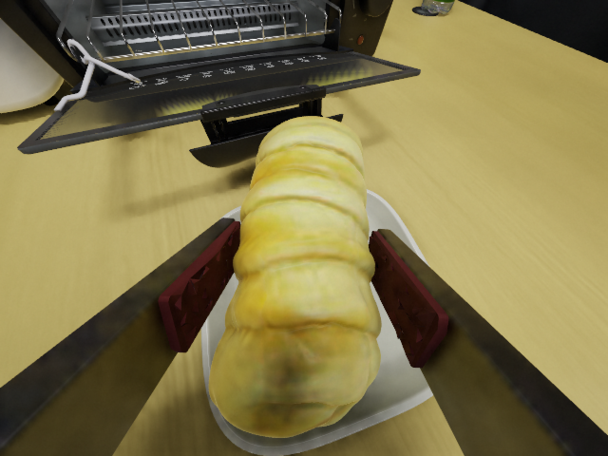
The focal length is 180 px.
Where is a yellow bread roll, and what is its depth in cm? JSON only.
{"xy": [299, 366], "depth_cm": 4.4}
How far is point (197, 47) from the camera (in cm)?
16.2
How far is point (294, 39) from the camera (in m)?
0.263
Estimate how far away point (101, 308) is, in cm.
11.8
